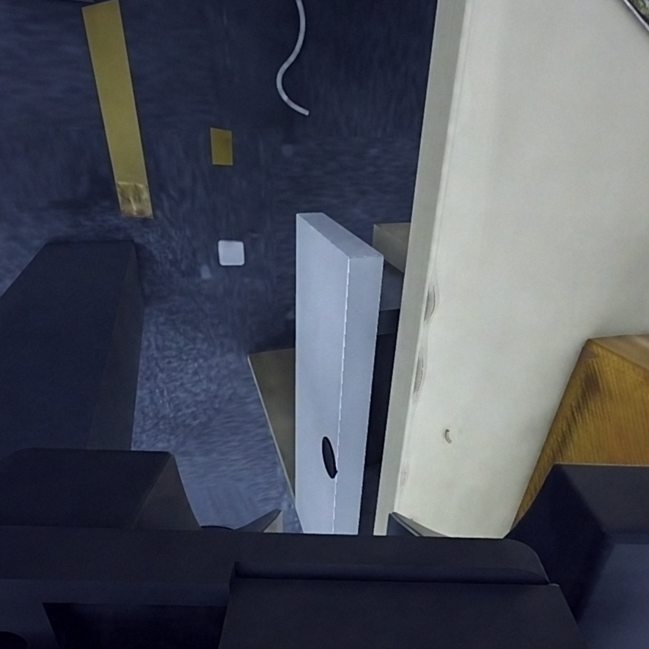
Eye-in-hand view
<question>What's the camera's distance to point (295,41) (centimetres)?</question>
<answer>74.7 centimeters</answer>
<question>What's the range from the camera to point (589,198) (centimetres)?</question>
<answer>16.2 centimeters</answer>
<question>Point (255,420) — depth (centimetres)?</question>
<answer>108.3 centimeters</answer>
<question>Looking at this photo, what's the depth of point (280,63) (centimetres)?</question>
<answer>75.5 centimeters</answer>
<question>What distance is there between point (605,391) and point (255,420) (centimetres)?</question>
<answer>96.5 centimeters</answer>
